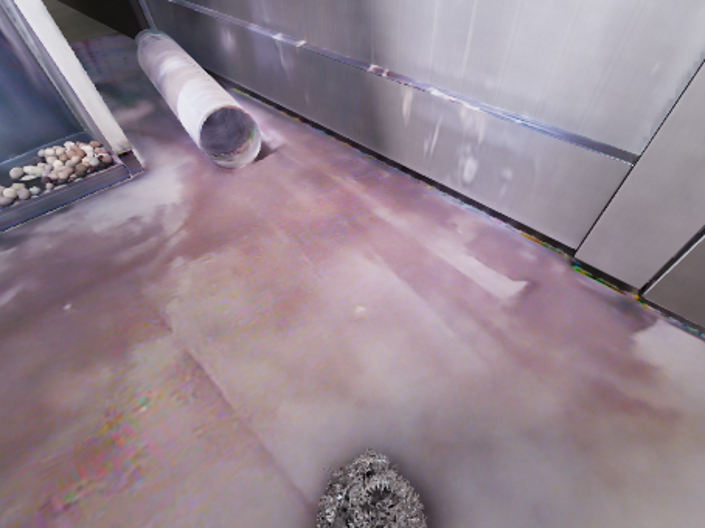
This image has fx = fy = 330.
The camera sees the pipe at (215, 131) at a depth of 17.1 in.
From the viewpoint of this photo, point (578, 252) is 9.2 in away.
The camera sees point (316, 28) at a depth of 13.8 in.
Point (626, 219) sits 7.8 in from the camera.
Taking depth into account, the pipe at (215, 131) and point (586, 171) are 15.7 in apart.
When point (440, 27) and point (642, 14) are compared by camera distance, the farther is point (440, 27).
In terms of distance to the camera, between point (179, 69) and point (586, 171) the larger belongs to point (179, 69).
